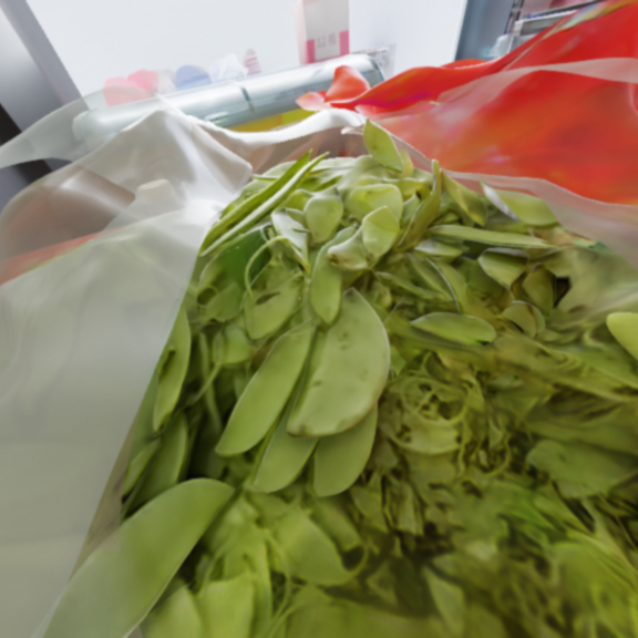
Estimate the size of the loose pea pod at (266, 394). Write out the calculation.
Real span ≈ 6.2 cm
Opposite edges: (233, 452), (309, 319)
Span in the image = sqrt((309 - 233)^2 + (452 - 319)^2) = 153 px
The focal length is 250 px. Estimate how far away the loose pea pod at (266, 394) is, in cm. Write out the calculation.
Distance = focal length * real span / span in the image = 250 * 6.2 / 153 = 10.1 cm
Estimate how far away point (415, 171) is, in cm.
20.8
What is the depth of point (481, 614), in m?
0.078
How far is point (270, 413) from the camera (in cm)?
9.5
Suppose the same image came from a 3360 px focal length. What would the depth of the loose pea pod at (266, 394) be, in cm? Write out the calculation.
Distance = focal length * real span / span in the image = 3360 * 6.2 / 153 = 136.2 cm
